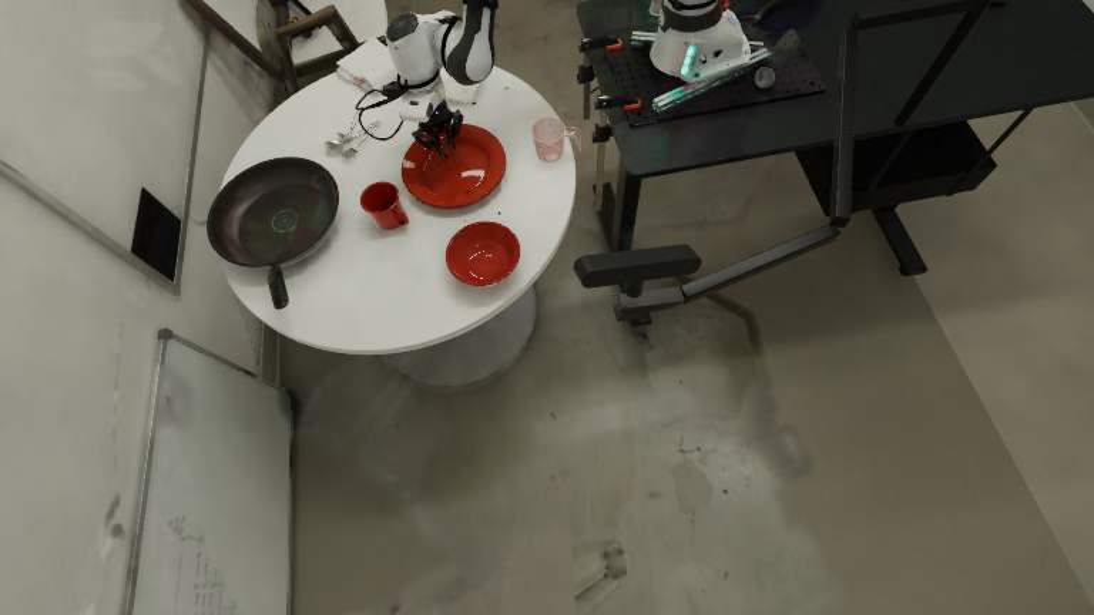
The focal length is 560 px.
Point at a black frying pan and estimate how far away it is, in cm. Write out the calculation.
Pixel: (271, 222)
Edge pixels: (243, 266), (306, 158)
Size in the image = √((306 − 243)² + (266 − 158)²) = 125 px
Actual size ≈ 30.7 cm
Depth = focal length × actual size / size in the image = 560 × 30.7 / 125 = 137.5 cm
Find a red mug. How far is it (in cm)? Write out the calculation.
Pixel: (388, 202)
Edge pixels: (374, 183), (391, 230)
Size in the image = √((391 − 374)² + (230 − 183)²) = 50 px
Actual size ≈ 11.4 cm
Depth = focal length × actual size / size in the image = 560 × 11.4 / 50 = 127.7 cm
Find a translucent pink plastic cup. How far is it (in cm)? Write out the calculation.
Pixel: (556, 131)
Edge pixels: (534, 146), (575, 127)
Size in the image = √((575 − 534)² + (146 − 127)²) = 45 px
Actual size ≈ 10.7 cm
Depth = focal length × actual size / size in the image = 560 × 10.7 / 45 = 133.2 cm
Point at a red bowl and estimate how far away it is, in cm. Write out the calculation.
Pixel: (497, 259)
Edge pixels: (446, 253), (519, 253)
Size in the image = 519 − 446 = 73 px
Actual size ≈ 16.3 cm
Depth = focal length × actual size / size in the image = 560 × 16.3 / 73 = 125.0 cm
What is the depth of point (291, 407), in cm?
193.3
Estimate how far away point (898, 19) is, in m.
0.976
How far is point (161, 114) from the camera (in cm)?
162.3
